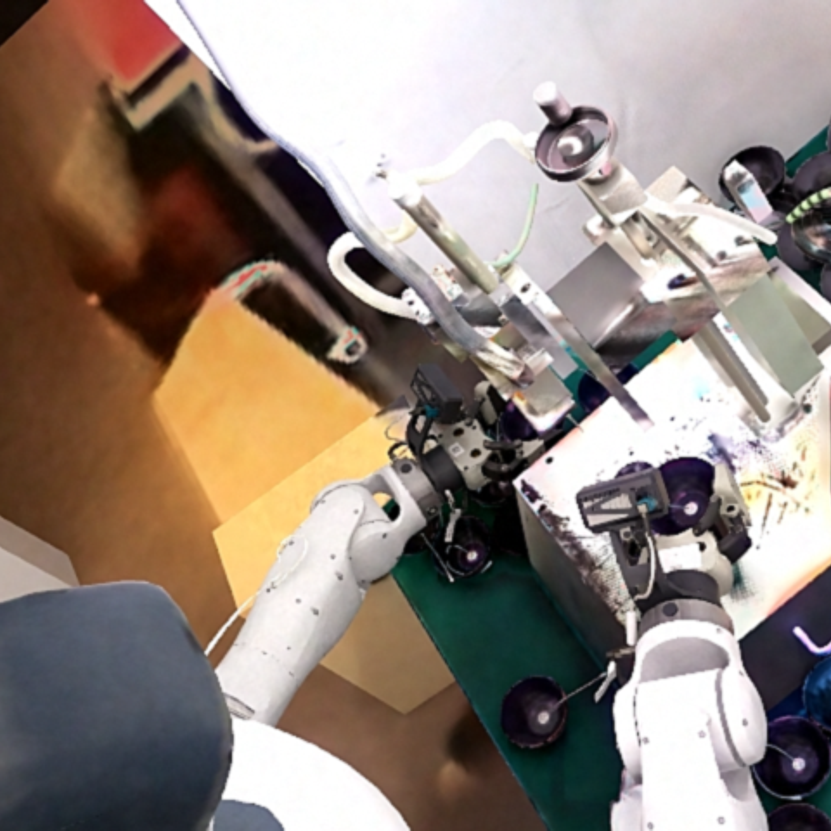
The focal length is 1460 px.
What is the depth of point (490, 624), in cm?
165.1
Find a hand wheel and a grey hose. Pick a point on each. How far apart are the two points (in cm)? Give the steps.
Hand wheel: at (565, 156), depth ≈ 107.3 cm
Grey hose: at (244, 97), depth ≈ 102.8 cm
Difference across the image ≈ 23.4 cm
Depth difference = 107.3 - 102.8 = 4.5 cm
Straight-line distance = √(difference across the image² + depth difference²) = √(23.4² + 4.5²) = 23.8 cm
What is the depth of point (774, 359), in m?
1.349
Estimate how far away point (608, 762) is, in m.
1.499
